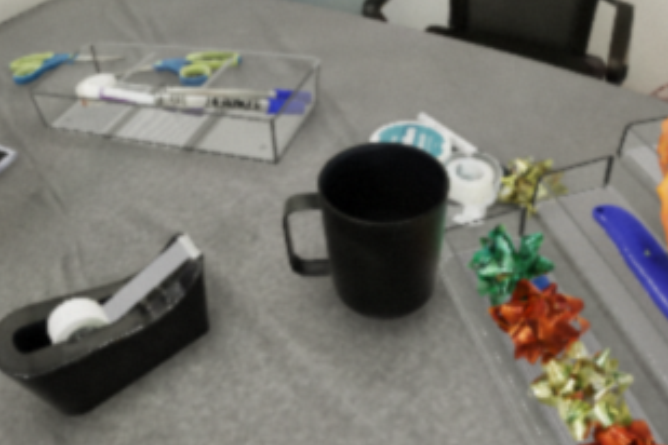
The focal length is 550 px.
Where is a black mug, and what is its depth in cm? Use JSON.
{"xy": [368, 264], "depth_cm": 33.7}
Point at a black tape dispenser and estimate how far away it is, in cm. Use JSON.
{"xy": [171, 314], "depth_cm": 33.3}
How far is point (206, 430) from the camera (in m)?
0.314
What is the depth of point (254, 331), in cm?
37.7
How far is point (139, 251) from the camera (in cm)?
43.3
